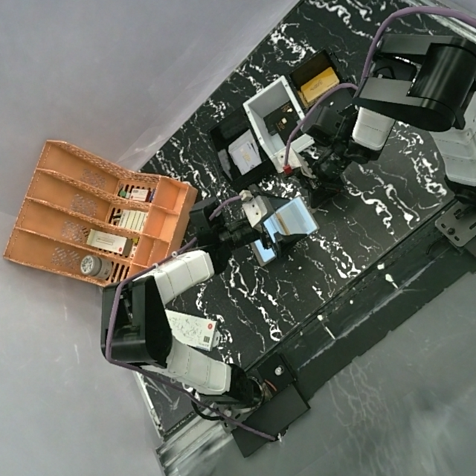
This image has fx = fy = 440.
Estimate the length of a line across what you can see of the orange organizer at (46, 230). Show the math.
Actual size ≈ 36.7 cm
Edges: (81, 279), (120, 166)
Size in the image = √((120 - 81)² + (279 - 166)²) = 120 px
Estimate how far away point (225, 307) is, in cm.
106.1
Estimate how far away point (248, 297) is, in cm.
103.6
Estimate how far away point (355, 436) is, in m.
0.835
